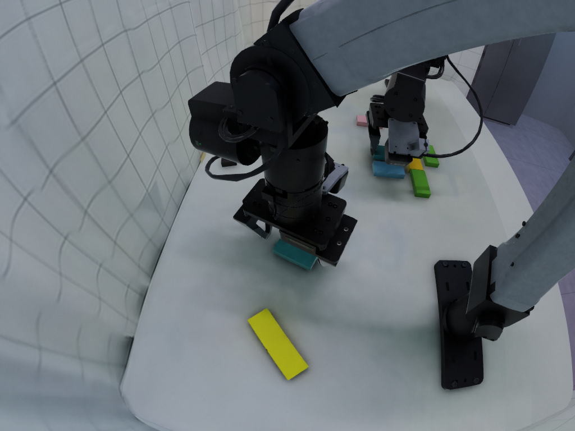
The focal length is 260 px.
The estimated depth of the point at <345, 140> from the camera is 54.1 centimetres.
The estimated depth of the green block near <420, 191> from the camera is 43.6 centimetres.
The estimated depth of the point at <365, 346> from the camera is 30.5 centimetres.
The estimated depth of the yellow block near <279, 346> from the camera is 30.0 centimetres.
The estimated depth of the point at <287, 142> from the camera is 16.2 centimetres.
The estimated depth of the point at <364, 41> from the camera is 10.2 centimetres.
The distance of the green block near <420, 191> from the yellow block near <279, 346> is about 35.7 centimetres.
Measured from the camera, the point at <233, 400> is 26.9 centimetres away.
